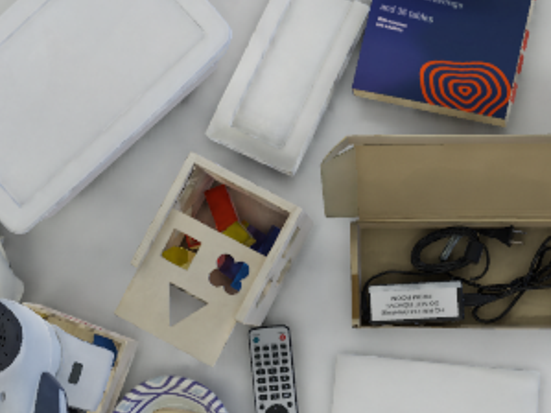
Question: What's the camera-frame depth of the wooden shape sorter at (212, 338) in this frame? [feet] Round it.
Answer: 5 ft.

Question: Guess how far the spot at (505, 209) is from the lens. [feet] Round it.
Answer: Approximately 5 ft.

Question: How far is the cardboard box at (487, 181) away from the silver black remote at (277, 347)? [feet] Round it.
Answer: Best guess: 1 ft.

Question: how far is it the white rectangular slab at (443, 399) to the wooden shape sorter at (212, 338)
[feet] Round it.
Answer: Roughly 1 ft in a straight line.

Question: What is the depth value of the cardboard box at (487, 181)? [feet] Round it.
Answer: Its depth is about 5 ft.

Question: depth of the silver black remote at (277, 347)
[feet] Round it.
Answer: Roughly 5 ft from the viewpoint.

